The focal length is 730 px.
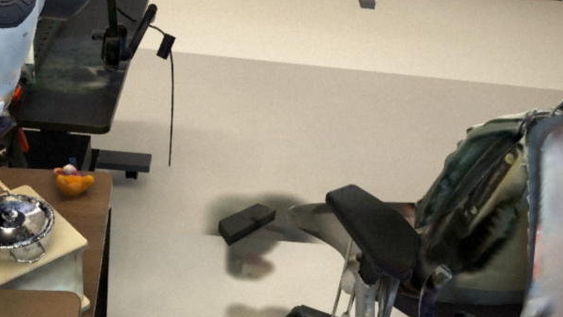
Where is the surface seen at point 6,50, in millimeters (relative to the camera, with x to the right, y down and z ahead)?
(-263, -103, 693)

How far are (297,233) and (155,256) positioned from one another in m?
0.444

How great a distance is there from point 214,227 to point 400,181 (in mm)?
708

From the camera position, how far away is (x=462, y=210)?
49.10 inches

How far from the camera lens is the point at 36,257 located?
2.812ft

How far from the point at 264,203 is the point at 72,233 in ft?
4.747

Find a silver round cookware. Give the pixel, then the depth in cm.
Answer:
(10,221), 85.7 cm

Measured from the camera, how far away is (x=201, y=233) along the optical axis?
2.174 metres

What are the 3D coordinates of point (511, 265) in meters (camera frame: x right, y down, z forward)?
(0.397, 0.185, 1.272)

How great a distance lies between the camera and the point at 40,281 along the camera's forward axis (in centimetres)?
87.2

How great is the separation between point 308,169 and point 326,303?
0.625 meters

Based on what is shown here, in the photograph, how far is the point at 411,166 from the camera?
262.2cm

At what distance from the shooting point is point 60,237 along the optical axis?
0.890 metres

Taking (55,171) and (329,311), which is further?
(329,311)

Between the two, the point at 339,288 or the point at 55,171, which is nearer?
the point at 55,171

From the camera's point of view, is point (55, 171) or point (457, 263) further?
point (457, 263)

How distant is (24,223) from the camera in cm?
85.8

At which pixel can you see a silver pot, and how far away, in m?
(21, 252), 0.838 m

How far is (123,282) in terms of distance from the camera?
77.35 inches
